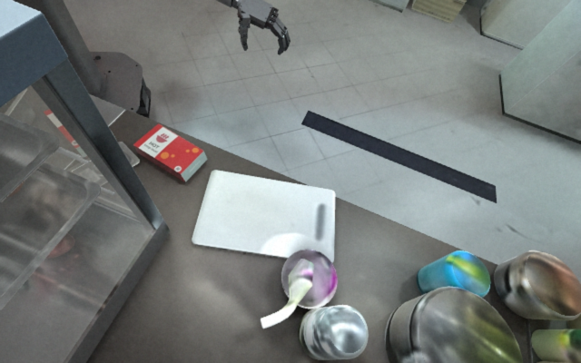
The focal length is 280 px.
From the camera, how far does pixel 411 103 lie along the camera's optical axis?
7.985ft

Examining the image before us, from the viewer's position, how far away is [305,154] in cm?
198.1

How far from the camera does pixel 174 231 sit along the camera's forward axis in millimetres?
794

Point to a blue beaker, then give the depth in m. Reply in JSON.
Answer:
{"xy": [462, 272], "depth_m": 0.692}

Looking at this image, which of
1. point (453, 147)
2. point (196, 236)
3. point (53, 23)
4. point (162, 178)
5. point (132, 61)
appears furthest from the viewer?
point (453, 147)

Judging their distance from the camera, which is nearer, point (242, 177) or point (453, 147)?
point (242, 177)

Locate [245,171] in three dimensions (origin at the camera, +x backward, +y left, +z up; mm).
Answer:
(-931, 150, 35)

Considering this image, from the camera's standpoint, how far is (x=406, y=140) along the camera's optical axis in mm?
2212

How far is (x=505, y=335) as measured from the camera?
2.063 feet

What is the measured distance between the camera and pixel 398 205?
190.3 centimetres

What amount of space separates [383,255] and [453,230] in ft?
4.261

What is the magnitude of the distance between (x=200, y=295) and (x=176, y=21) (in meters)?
2.542

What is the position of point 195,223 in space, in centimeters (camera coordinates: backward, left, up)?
(-81.6, 27.8, -12.4)

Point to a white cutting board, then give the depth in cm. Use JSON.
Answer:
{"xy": [251, 228], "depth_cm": 82.5}

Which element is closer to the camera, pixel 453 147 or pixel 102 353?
pixel 102 353

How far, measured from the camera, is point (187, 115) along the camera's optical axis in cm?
197.6

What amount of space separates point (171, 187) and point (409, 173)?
5.672 feet

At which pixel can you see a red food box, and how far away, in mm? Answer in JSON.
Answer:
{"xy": [172, 158], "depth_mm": 841}

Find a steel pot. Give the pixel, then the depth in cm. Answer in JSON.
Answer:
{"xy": [527, 281], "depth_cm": 77.4}

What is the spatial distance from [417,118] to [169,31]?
7.311 feet

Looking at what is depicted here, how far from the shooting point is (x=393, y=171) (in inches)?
80.34
